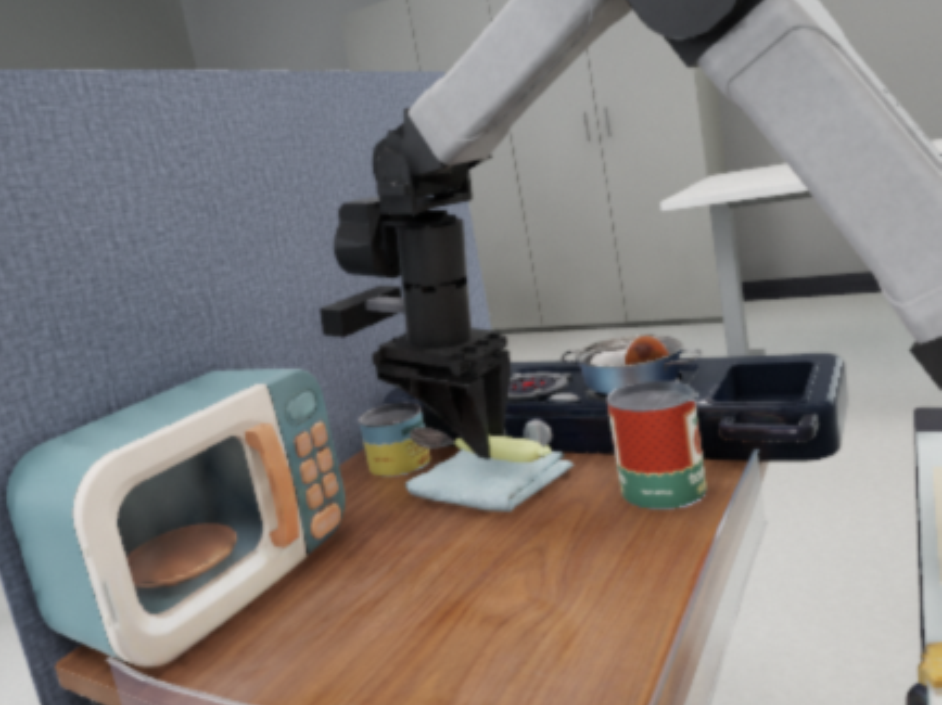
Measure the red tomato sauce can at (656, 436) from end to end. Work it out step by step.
Actual size ≈ 10.4 cm
Edge pixels: (651, 382), (663, 509)
Size in pixels = √((663 − 651)² + (509 − 382)²) = 128 px
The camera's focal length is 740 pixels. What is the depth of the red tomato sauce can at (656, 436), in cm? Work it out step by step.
Depth = focal length × actual size / size in pixels = 740 × 10.4 / 128 = 60.1 cm
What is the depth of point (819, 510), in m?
1.777
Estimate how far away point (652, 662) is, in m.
0.413
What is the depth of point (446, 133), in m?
0.556
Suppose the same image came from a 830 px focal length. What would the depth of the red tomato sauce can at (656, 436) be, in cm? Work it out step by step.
Depth = focal length × actual size / size in pixels = 830 × 10.4 / 128 = 67.4 cm
